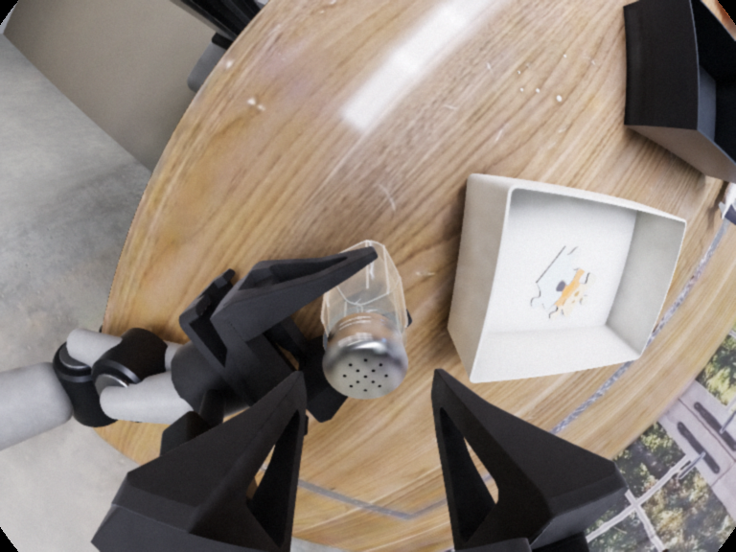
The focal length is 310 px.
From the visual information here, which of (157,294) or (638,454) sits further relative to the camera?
(638,454)

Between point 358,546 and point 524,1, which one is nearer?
point 524,1

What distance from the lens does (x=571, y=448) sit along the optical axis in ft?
0.149

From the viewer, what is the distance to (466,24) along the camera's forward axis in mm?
141

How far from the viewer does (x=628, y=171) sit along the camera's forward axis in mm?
175

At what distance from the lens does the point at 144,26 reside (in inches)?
27.73

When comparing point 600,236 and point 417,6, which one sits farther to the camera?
point 600,236

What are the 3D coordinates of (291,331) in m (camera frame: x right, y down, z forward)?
(-0.051, 0.037, 0.198)

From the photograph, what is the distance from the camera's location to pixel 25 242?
14.92 inches

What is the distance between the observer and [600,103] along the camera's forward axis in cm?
15.6

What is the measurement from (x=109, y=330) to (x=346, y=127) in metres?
0.290

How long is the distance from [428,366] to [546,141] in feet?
0.636

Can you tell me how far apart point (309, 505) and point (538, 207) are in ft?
1.492

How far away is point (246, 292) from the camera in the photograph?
14.0 cm

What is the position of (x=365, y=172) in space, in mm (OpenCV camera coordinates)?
(-1, -63, 181)

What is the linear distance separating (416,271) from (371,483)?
28.2cm

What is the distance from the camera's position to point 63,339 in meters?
0.367
